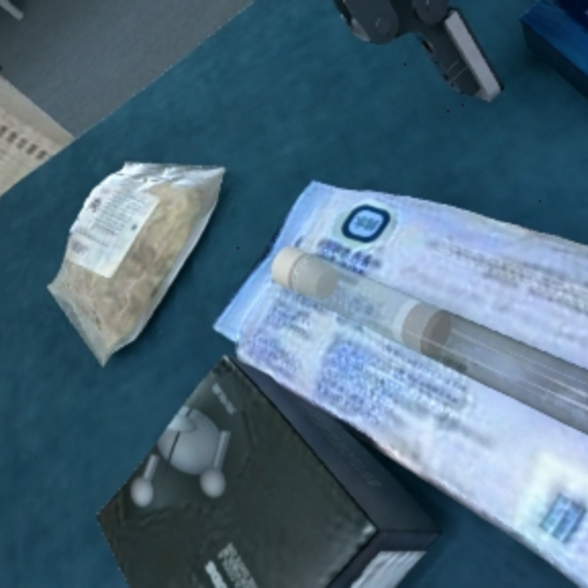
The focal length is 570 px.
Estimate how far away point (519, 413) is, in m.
0.21
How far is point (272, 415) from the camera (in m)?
0.23
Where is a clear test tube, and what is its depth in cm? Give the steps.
Pixel: (456, 346)
Edges: (522, 402), (547, 352)
Apparent size = √((547 − 522)² + (402 − 352)²) = 56 px
Actual size ≈ 1.9 cm
Depth = focal length × actual size ÷ apparent size = 570 × 1.9 ÷ 56 = 19.3 cm
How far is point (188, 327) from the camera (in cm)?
38.6
